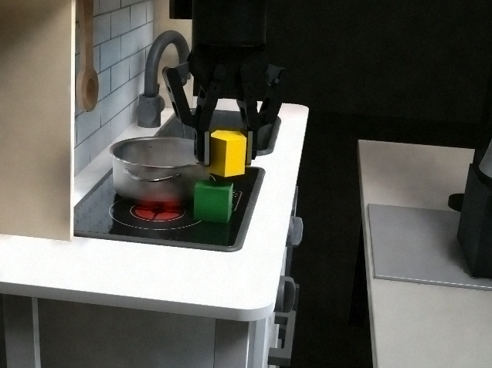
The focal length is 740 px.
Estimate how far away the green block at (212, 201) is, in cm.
81.2
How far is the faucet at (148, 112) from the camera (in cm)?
118.4
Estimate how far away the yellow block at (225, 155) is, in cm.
82.0
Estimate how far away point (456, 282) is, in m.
0.967
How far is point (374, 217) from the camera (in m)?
1.175
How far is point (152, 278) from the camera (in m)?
0.674
